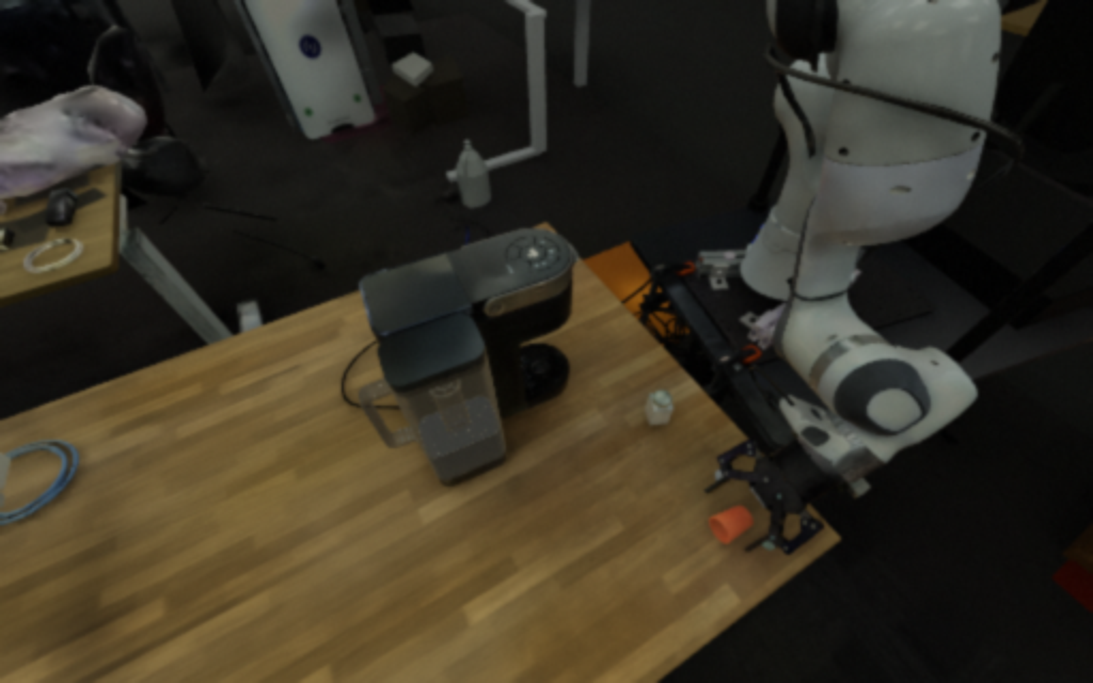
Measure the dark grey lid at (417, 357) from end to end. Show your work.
True size ≈ 12.0 cm
Endpoints: (382, 370), (480, 334)
Apparent size = √((480 - 382)² + (370 - 334)²) = 104 px
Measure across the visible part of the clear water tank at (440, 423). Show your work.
True size ≈ 16.3 cm
Endpoints: (380, 436), (499, 411)
Apparent size = √((499 - 380)² + (436 - 411)²) = 122 px
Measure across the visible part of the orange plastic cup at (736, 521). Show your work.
True size ≈ 6.3 cm
Endpoints: (713, 533), (751, 514)
Apparent size = √((751 - 713)² + (533 - 514)²) = 42 px
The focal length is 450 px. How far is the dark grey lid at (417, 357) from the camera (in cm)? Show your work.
Distance = focal length · true size / apparent size = 450 · 12.0 / 104 = 51.9 cm
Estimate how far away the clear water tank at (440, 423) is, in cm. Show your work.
Distance = focal length · true size / apparent size = 450 · 16.3 / 122 = 60.1 cm
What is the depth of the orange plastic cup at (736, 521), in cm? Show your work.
Distance = focal length · true size / apparent size = 450 · 6.3 / 42 = 67.5 cm
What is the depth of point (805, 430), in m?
0.557
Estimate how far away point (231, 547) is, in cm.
69.0
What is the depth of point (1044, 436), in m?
1.569
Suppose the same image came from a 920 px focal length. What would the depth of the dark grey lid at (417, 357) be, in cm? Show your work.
Distance = focal length · true size / apparent size = 920 · 12.0 / 104 = 106.2 cm
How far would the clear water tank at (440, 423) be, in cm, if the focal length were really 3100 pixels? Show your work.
Distance = focal length · true size / apparent size = 3100 · 16.3 / 122 = 414.2 cm
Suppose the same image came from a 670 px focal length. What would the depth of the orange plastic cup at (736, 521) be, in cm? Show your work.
Distance = focal length · true size / apparent size = 670 · 6.3 / 42 = 100.5 cm
